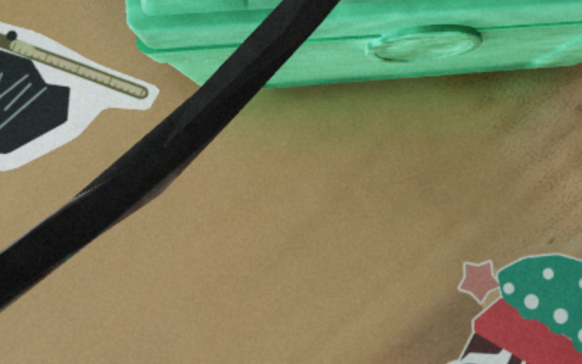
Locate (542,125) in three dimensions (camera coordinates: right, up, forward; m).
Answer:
(0.087, 0.019, 0.202)

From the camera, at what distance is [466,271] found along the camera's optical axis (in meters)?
0.199

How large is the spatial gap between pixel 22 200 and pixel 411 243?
0.127m

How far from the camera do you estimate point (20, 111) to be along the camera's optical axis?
20.9 centimetres

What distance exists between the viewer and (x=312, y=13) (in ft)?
0.238

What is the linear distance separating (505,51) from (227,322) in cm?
12.2

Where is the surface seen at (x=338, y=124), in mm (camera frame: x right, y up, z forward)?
(16, 19, 205)

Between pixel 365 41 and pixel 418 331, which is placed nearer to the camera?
pixel 365 41

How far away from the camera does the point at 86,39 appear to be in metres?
0.210

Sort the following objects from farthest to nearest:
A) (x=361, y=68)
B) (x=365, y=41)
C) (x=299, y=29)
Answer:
(x=361, y=68)
(x=365, y=41)
(x=299, y=29)

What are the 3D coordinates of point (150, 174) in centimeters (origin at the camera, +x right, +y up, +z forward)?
(-1.5, 0.1, 6.9)

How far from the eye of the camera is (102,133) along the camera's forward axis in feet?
0.681

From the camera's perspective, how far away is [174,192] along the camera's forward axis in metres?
0.205

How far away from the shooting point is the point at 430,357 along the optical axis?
0.198 metres

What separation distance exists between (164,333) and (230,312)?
2.1 cm

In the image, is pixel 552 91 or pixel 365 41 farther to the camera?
pixel 552 91

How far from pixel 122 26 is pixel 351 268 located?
0.111m

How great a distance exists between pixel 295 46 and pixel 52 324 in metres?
0.162

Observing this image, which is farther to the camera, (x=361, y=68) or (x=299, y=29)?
(x=361, y=68)

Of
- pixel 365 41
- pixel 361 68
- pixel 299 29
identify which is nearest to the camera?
pixel 299 29

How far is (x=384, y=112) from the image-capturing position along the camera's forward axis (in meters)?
0.204

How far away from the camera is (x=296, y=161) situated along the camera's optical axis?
204 mm

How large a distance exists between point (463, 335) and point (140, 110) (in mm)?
130
